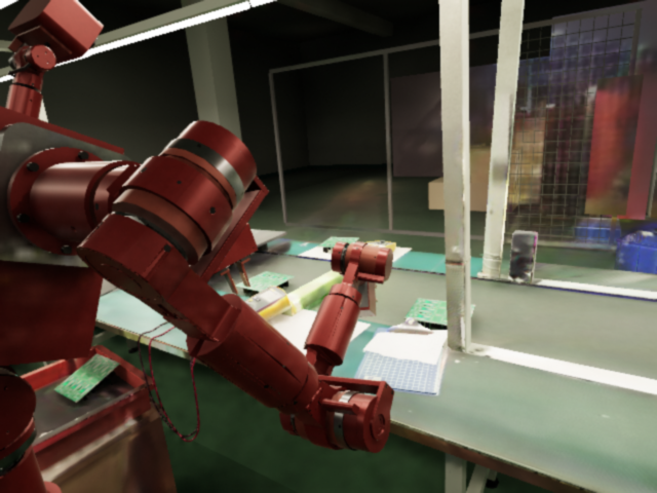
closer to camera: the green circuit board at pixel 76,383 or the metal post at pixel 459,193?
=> The metal post, I think.
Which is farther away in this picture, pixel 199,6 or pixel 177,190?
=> Looks like pixel 199,6.
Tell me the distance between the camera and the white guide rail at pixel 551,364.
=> The camera is 81.5cm from the white guide rail at pixel 551,364.
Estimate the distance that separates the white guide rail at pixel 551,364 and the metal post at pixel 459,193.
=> About 38.5cm apart.
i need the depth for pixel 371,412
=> I'd estimate 50.1cm.
